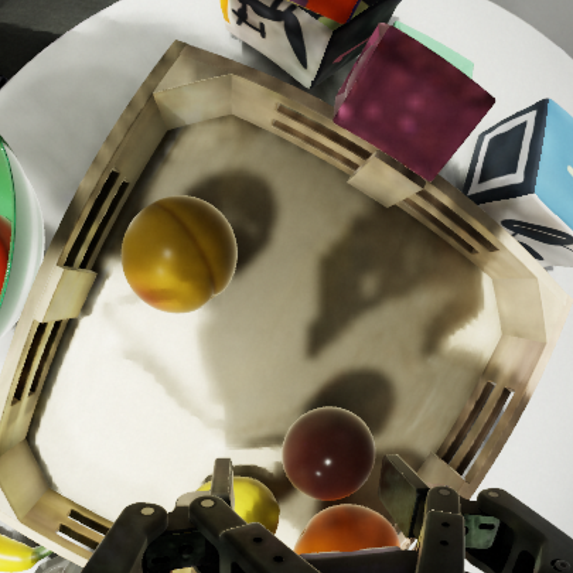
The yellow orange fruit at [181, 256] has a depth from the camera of 0.163 m.
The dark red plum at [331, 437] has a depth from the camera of 0.184 m.
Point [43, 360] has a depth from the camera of 0.196 m.
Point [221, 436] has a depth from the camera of 0.219 m.
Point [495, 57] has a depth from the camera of 0.265 m.
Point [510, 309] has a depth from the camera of 0.234 m.
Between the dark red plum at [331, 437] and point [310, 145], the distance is 0.168 m.
